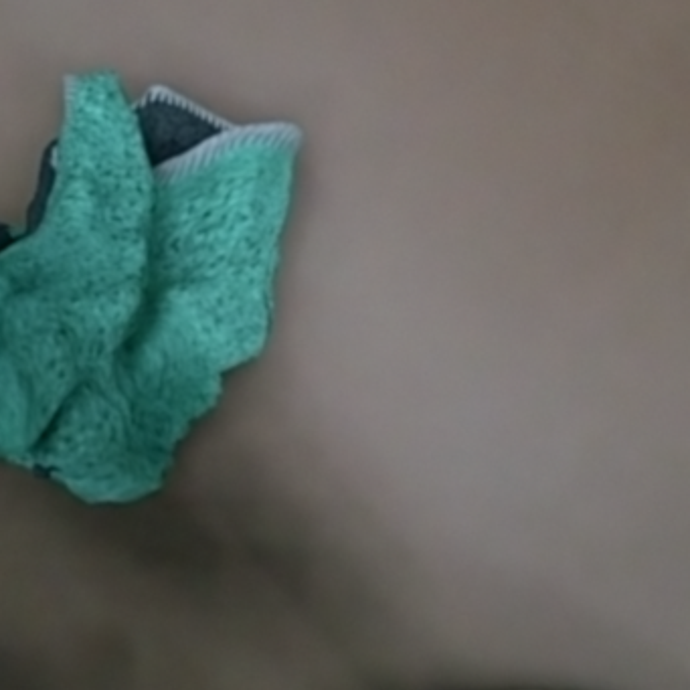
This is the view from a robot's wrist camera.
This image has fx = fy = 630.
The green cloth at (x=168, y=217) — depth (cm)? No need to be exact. 18 cm
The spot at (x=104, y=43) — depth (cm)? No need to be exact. 19 cm
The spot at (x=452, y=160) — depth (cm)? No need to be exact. 21 cm
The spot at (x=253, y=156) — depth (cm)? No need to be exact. 18 cm
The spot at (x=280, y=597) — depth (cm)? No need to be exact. 20 cm
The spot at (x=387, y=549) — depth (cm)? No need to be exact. 21 cm
